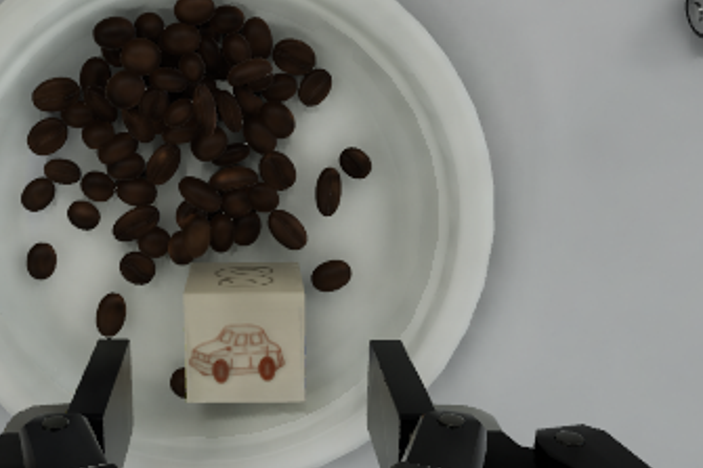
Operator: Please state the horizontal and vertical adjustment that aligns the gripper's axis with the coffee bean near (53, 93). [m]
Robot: left by 0.051 m and up by 0.060 m
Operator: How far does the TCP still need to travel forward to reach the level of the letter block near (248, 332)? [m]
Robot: about 0.019 m
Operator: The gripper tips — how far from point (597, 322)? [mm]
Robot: about 113 mm
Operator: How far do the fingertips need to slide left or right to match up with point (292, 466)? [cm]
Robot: right by 1.2 cm
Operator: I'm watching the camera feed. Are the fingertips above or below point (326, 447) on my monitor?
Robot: above
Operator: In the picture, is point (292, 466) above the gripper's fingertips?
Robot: no
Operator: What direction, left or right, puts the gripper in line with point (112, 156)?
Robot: left
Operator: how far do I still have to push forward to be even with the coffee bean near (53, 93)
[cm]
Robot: about 4.1 cm
